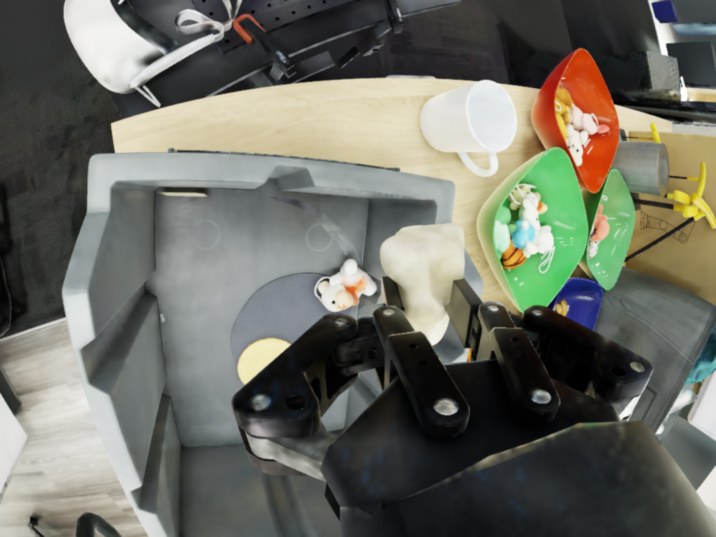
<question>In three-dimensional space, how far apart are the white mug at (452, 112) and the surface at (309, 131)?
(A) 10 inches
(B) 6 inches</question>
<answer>B</answer>
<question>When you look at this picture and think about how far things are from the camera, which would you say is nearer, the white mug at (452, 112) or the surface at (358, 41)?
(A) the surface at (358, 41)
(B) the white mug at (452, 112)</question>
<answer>B</answer>
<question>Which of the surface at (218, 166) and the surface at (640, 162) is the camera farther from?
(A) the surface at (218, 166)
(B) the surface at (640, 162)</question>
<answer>B</answer>
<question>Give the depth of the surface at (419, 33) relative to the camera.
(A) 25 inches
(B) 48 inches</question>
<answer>B</answer>
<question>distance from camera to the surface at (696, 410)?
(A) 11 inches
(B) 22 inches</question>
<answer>B</answer>
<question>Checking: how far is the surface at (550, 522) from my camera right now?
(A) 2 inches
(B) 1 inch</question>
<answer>B</answer>
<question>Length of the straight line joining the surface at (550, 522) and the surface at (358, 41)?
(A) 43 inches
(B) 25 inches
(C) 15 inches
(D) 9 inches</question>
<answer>B</answer>
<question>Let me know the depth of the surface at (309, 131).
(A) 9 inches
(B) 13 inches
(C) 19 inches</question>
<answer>B</answer>
